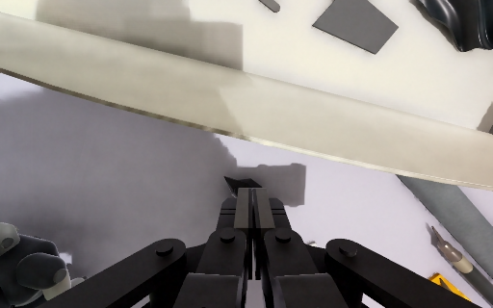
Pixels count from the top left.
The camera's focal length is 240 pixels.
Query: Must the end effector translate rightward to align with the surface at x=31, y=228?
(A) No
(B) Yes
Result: (A) No
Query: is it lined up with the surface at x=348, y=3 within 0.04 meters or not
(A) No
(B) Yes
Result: (A) No
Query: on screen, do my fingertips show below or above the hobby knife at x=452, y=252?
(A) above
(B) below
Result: (A) above
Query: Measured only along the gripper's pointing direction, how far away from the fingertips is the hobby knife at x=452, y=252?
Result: 1.9 centimeters.
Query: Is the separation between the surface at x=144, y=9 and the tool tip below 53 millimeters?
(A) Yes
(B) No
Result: (B) No
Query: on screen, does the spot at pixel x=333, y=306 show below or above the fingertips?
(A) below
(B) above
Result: (A) below
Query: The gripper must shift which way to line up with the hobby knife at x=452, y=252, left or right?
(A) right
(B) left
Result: (A) right
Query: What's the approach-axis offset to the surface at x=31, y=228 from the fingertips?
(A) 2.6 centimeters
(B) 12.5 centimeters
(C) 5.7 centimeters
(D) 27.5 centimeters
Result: (A) 2.6 centimeters
